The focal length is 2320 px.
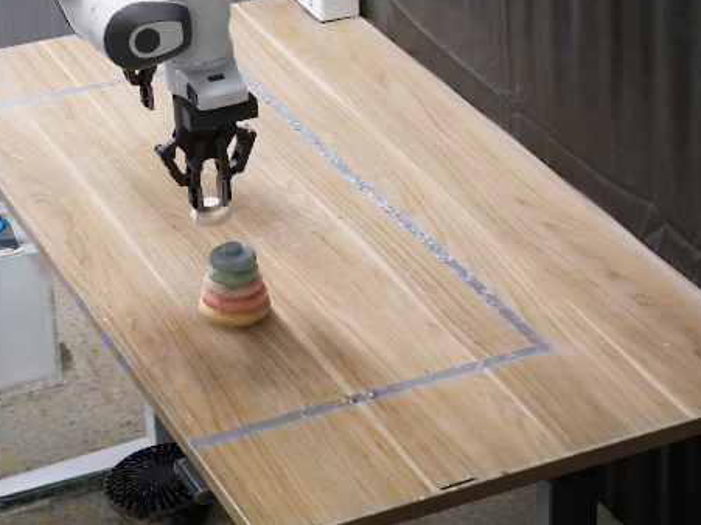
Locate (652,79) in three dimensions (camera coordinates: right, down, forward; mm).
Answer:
(395, -239, 3042)

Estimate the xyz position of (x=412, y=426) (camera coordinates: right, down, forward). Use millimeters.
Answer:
(75, 197, 2789)

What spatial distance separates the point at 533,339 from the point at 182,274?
50.1cm

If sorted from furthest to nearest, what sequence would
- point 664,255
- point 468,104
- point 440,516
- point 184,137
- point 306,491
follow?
1. point 440,516
2. point 468,104
3. point 664,255
4. point 184,137
5. point 306,491

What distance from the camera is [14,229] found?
447.4cm

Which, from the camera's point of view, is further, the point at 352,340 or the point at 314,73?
the point at 314,73

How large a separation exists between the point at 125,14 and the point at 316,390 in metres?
0.517

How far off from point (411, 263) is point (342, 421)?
40.4 centimetres

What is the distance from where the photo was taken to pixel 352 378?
2889 mm

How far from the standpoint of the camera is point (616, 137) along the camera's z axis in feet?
10.423

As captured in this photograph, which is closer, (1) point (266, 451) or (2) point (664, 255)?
(1) point (266, 451)

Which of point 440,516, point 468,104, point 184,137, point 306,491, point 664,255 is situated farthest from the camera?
point 440,516

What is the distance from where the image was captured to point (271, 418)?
2813mm

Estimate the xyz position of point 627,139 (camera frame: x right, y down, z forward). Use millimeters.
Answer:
(375, -168, 3150)

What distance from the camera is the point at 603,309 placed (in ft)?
9.910

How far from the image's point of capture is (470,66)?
355.9 centimetres

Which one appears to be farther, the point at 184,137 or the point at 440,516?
the point at 440,516

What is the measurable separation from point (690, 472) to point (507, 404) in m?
0.503

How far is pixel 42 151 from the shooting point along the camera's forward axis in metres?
3.485

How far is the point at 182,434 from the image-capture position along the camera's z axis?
2788 mm

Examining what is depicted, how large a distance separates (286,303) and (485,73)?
0.637 metres

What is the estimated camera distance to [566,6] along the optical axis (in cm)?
320.3

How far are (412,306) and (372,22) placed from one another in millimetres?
974
